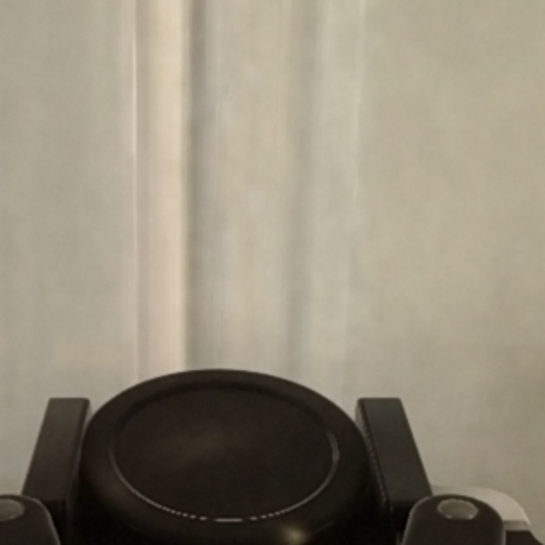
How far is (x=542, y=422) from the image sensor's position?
26.2 cm

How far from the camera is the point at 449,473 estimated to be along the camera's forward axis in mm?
267

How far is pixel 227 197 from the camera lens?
243 millimetres

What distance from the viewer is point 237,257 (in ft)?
0.82

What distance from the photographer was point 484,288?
0.812 ft

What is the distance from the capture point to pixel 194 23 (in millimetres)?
228

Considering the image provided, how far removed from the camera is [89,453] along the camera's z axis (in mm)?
185

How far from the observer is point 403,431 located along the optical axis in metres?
0.19

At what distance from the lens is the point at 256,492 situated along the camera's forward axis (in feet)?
0.59
